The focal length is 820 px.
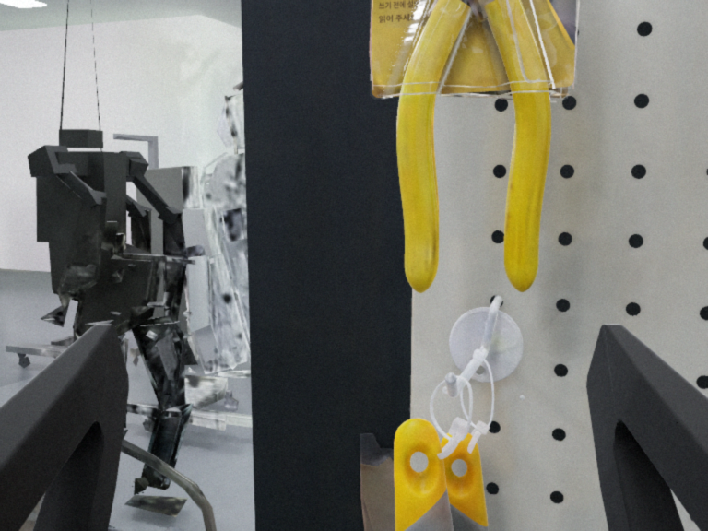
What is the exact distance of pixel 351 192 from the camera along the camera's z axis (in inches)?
17.16

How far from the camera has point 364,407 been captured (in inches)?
17.71

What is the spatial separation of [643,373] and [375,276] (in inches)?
13.01

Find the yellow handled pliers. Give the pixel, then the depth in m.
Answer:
(426,31), 0.263 m

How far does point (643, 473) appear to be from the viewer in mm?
118

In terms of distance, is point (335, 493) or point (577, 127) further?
point (335, 493)

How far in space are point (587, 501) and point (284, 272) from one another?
7.68 inches

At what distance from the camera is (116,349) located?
12.7cm

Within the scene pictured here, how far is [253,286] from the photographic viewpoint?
0.46 meters

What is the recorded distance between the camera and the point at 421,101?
0.27 m

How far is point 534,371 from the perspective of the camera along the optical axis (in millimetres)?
366

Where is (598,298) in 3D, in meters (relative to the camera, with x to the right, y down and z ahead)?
(0.105, 0.014, 0.354)

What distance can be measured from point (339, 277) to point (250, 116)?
0.328 ft

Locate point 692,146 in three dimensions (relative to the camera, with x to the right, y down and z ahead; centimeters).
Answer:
(13.8, -4.9, 33.5)

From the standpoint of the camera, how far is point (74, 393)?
108mm

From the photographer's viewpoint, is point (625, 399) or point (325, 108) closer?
point (625, 399)

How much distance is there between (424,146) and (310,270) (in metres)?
0.19

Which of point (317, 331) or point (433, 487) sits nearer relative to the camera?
point (433, 487)
